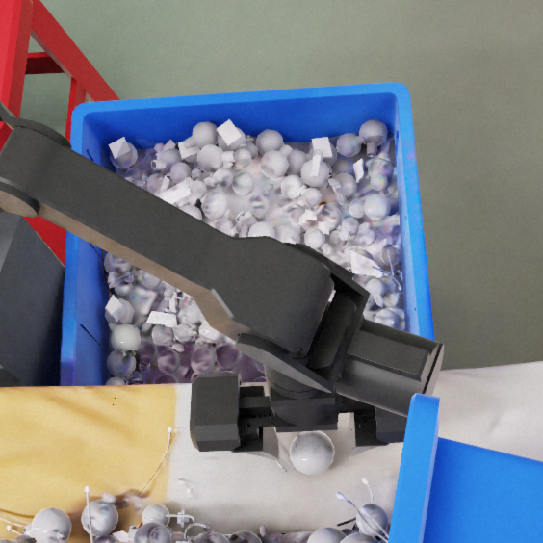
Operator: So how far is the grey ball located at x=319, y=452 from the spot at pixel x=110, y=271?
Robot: Around 0.46 meters
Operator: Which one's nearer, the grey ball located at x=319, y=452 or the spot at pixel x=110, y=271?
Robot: The grey ball located at x=319, y=452
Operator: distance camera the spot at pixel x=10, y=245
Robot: Around 1.02 meters
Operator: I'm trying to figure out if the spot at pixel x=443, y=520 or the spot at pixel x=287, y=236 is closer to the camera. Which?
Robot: The spot at pixel x=443, y=520
